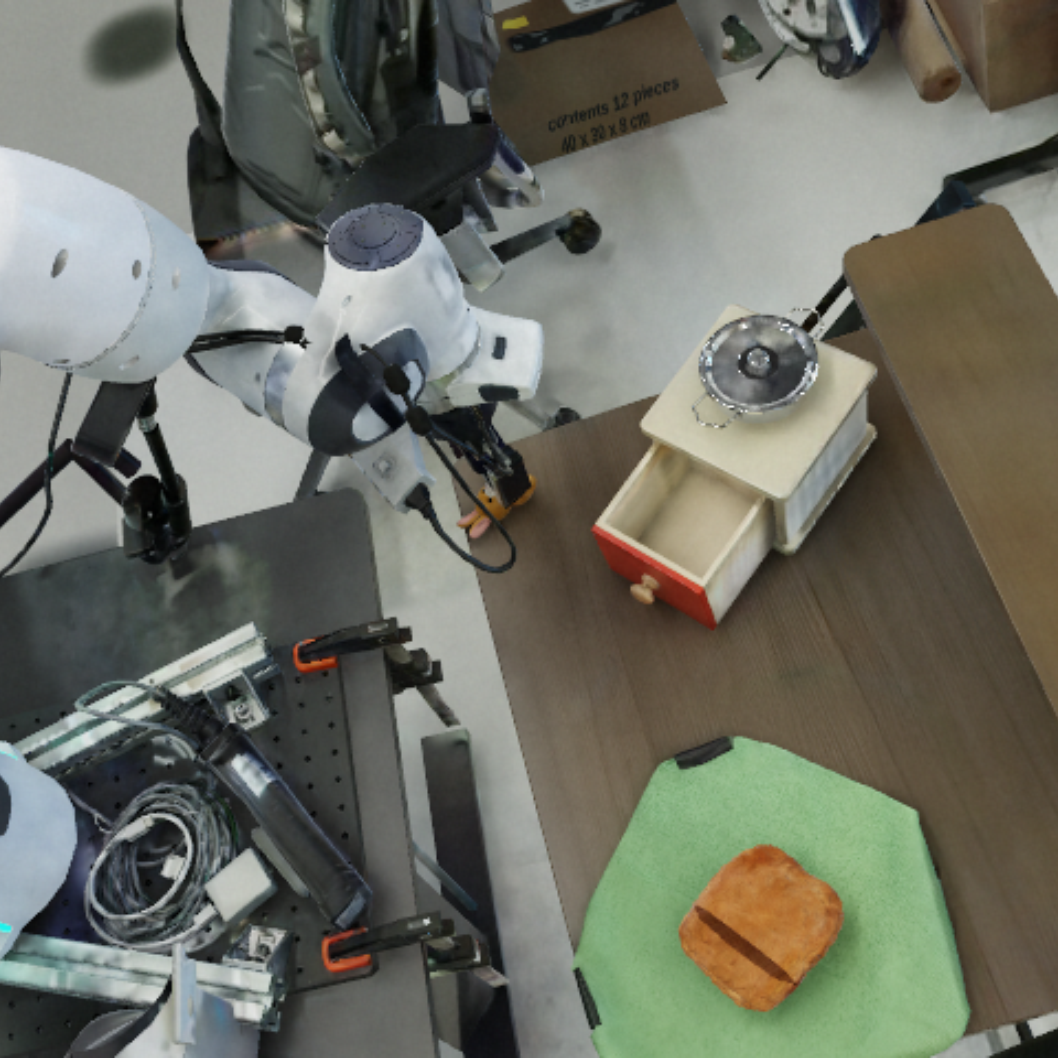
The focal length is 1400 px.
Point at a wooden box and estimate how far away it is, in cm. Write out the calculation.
Location: (702, 516)
Edge pixels: (650, 407), (815, 523)
Apparent size = √((815 - 650)² + (523 - 407)²) = 202 px
Physical size ≈ 18.4 cm
Depth = focal length · physical size / apparent size = 1400 · 18.4 / 202 = 127.5 cm
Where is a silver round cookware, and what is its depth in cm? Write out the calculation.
Location: (746, 378)
Edge pixels: (701, 364), (817, 364)
Apparent size = 817 - 701 = 116 px
Physical size ≈ 9.6 cm
Depth = focal length · physical size / apparent size = 1400 · 9.6 / 116 = 115.9 cm
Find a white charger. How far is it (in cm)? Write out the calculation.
Location: (230, 898)
Edge pixels: (217, 907), (266, 866)
Apparent size = √((266 - 217)² + (907 - 866)²) = 64 px
Physical size ≈ 5.2 cm
Depth = focal length · physical size / apparent size = 1400 · 5.2 / 64 = 113.8 cm
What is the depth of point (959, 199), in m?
1.232
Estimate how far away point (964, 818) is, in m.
1.113
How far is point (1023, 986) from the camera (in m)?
1.048
